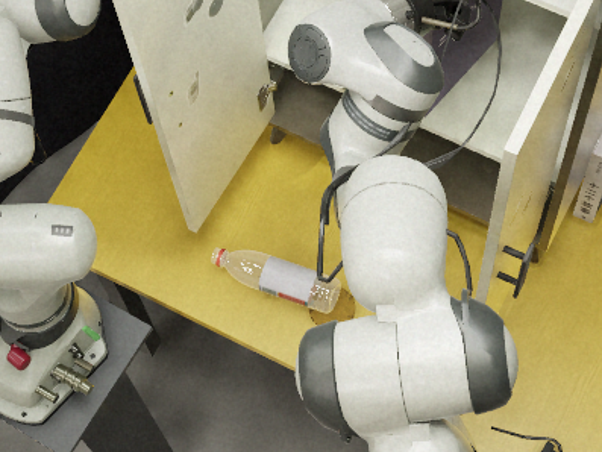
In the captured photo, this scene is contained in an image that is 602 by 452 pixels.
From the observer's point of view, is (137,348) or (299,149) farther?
(299,149)

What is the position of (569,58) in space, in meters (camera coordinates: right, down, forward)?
(0.292, -0.182, 1.528)

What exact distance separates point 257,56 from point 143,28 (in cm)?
44.6

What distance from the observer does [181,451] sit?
3.019m

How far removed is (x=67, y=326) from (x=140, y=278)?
387 millimetres

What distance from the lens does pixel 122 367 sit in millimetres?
2106

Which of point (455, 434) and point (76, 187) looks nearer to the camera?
point (455, 434)

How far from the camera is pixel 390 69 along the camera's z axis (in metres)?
1.591

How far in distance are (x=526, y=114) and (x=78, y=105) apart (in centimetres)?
190.8

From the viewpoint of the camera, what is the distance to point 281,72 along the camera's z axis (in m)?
2.248

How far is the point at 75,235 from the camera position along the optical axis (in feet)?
5.811

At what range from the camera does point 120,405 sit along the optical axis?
2339 mm

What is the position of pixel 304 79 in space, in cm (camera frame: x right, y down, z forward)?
(0.4, -17.0, 162.1)

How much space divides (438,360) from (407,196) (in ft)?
0.553

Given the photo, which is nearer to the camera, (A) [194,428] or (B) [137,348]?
(B) [137,348]

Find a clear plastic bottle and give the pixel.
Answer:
[241, 266]

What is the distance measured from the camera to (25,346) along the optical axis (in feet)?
6.488

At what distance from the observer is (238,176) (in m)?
2.446
